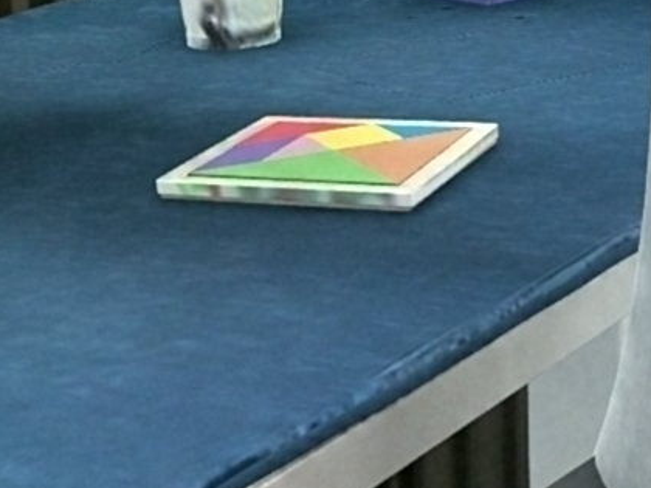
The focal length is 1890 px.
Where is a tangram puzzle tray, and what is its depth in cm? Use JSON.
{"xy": [177, 180], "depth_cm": 82.8}
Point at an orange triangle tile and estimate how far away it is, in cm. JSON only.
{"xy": [392, 157], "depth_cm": 83.6}
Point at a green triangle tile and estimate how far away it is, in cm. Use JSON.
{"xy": [327, 171], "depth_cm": 82.2}
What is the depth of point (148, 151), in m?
0.917
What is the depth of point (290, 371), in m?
0.624
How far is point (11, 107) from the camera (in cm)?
103.1
